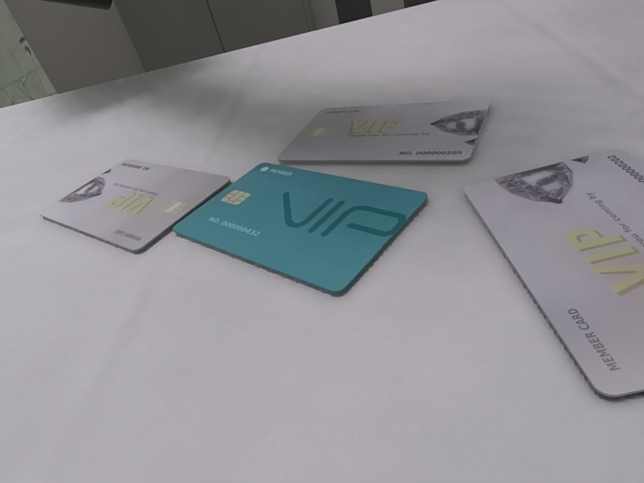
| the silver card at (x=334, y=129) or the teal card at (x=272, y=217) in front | The teal card |
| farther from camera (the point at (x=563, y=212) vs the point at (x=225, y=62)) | The point at (x=225, y=62) |
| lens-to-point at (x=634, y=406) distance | 94 millimeters |
